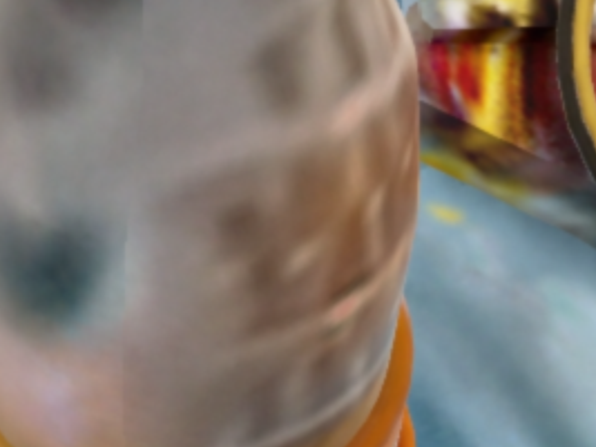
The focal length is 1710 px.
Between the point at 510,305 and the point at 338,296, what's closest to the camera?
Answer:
the point at 338,296
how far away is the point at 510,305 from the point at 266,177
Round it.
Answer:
10 centimetres
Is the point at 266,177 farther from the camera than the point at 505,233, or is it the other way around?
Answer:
the point at 505,233
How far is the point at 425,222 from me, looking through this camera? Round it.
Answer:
24 centimetres
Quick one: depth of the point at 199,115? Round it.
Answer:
13 centimetres
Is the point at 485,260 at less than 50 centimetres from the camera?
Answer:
yes
